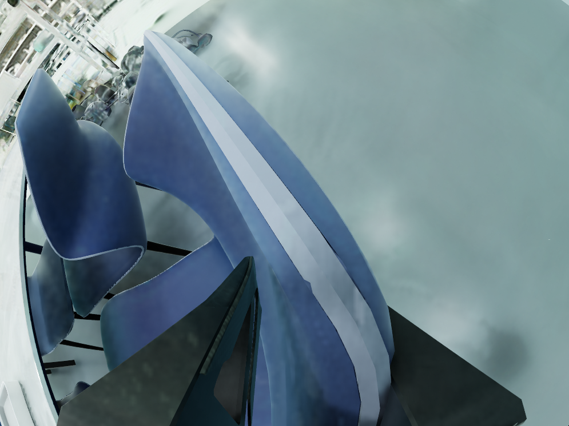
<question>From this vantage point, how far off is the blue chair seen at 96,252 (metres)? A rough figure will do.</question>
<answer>0.40 m</answer>
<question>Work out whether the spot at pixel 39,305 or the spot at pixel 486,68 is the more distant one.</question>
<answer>the spot at pixel 486,68</answer>
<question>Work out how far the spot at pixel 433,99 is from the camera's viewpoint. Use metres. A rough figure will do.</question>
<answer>0.87 m</answer>
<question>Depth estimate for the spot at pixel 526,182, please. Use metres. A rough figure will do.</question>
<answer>0.67 m</answer>
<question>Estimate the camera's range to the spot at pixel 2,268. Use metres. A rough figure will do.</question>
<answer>0.31 m</answer>
